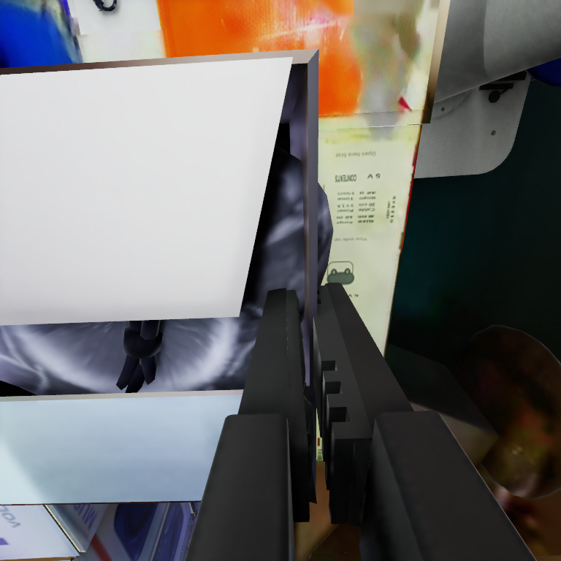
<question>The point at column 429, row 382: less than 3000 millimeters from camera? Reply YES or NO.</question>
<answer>YES</answer>
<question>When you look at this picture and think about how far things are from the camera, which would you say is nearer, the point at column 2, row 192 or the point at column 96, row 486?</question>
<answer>The point at column 2, row 192</answer>
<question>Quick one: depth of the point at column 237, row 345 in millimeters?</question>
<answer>67 millimeters</answer>
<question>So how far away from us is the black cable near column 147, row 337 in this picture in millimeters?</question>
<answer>64 millimeters</answer>
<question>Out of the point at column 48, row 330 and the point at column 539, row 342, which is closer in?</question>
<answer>The point at column 48, row 330</answer>
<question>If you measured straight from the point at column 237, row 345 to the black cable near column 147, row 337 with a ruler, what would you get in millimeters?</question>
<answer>20 millimeters</answer>
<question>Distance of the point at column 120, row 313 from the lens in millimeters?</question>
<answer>52 millimeters</answer>
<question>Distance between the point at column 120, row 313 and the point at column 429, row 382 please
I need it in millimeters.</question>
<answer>1486 millimeters</answer>
